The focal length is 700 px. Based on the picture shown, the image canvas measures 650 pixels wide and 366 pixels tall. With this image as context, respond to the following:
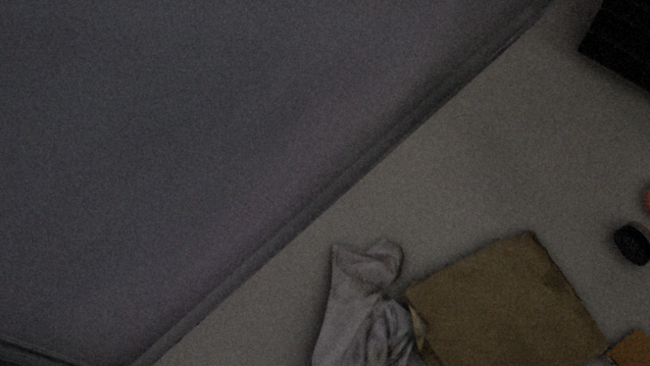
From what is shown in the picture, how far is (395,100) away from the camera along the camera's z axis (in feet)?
3.590

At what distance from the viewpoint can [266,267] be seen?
1052mm

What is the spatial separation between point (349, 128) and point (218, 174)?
0.275m

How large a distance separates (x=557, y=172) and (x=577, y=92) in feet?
0.485

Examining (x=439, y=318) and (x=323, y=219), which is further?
(x=323, y=219)

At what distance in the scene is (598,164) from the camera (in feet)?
3.571

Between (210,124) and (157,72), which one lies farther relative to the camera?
(210,124)

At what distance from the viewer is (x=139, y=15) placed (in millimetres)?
530

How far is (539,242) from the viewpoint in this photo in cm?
103.4

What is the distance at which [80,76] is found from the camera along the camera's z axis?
53.0 centimetres

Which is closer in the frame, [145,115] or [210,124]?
[145,115]

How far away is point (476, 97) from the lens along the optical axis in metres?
1.141

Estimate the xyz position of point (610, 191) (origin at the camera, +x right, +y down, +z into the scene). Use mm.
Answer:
(444, 13, 1071)

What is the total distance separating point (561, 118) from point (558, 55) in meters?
0.116

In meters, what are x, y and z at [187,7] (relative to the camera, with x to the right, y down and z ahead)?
(-0.107, -0.137, 0.564)

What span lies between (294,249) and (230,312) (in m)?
0.132

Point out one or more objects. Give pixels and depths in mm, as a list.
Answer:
- brown folded cloth (488, 312): 988 mm
- white cloth (352, 342): 970 mm

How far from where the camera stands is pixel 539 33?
1.180m
